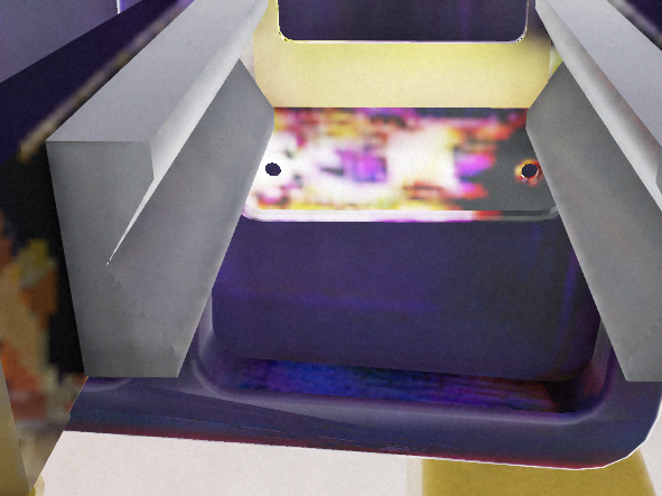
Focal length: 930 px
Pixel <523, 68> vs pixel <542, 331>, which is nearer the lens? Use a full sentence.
The nearer to the camera, of pixel <523, 68> and pixel <542, 331>, is pixel <523, 68>.
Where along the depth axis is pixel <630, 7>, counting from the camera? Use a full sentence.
The depth of pixel <630, 7> is 10.7 centimetres.
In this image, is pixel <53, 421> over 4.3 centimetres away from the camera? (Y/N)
Y
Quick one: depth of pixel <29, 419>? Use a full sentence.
Pixel <29, 419> has a depth from the camera of 6.5 centimetres.
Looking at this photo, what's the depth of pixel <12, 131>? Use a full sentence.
The z-distance from the camera to pixel <12, 131> is 6.7 centimetres.
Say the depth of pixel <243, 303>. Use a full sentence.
Pixel <243, 303> is at a depth of 18.2 centimetres.
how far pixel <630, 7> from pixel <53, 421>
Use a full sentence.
The real-world distance between pixel <630, 7> and pixel <53, 421> is approximately 7.9 centimetres.
